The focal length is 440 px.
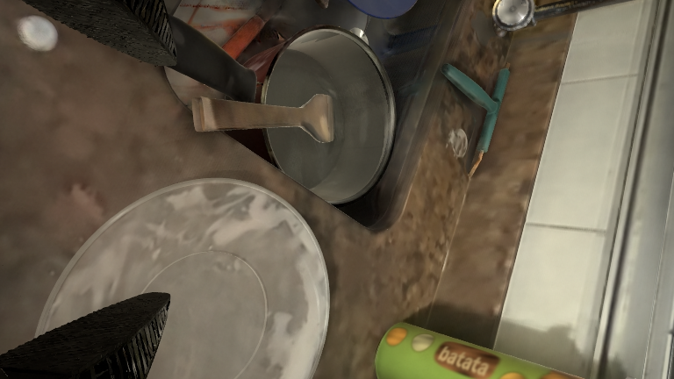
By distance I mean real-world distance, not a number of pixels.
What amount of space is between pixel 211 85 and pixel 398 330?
0.324m

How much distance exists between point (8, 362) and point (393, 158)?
0.478m

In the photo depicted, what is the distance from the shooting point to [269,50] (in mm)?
464

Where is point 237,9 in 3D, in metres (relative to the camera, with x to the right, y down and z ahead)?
(-0.112, -0.203, 0.497)

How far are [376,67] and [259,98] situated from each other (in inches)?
6.71

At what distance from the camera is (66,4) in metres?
0.126

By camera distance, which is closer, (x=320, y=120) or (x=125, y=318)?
(x=125, y=318)

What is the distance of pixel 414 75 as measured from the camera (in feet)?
1.998

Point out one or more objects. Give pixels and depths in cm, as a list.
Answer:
- orange handled knife [265,12]: 51.6 cm
- wooden utensil [316,112]: 52.1 cm
- teal squeegee [461,83]: 55.1 cm

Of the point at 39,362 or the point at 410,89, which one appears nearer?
the point at 39,362

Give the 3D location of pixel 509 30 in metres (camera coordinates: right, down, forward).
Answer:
(0.221, -0.204, 0.565)

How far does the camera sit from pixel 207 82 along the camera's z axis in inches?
13.13

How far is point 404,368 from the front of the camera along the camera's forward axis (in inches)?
17.87

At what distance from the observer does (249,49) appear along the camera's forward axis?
51.0cm

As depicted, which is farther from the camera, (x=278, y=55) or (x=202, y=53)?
(x=278, y=55)

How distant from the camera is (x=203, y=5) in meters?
0.469

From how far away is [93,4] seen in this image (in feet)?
0.413
